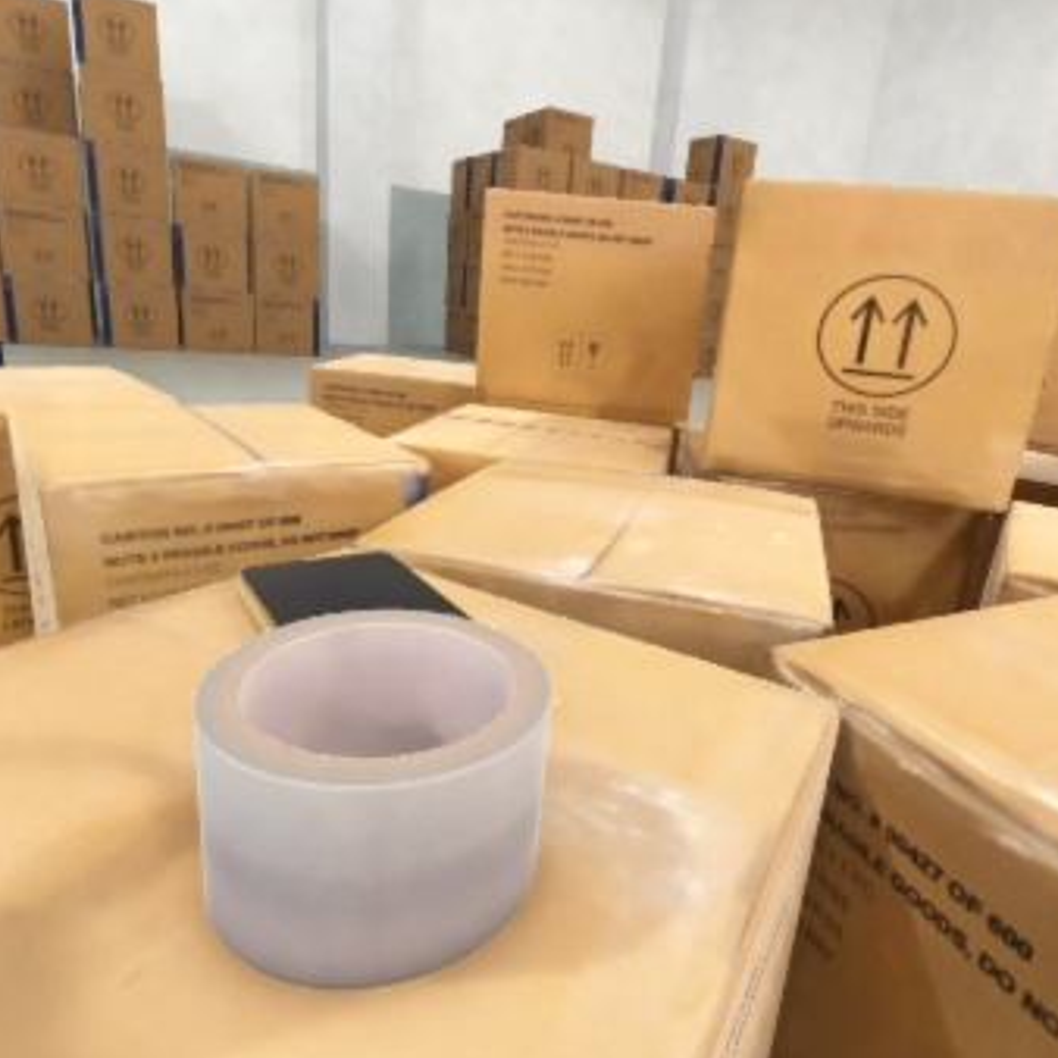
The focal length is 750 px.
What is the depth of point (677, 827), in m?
0.262
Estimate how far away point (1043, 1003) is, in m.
0.285
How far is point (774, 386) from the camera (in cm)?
82.3
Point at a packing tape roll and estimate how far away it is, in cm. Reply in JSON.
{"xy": [364, 834], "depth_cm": 17.7}
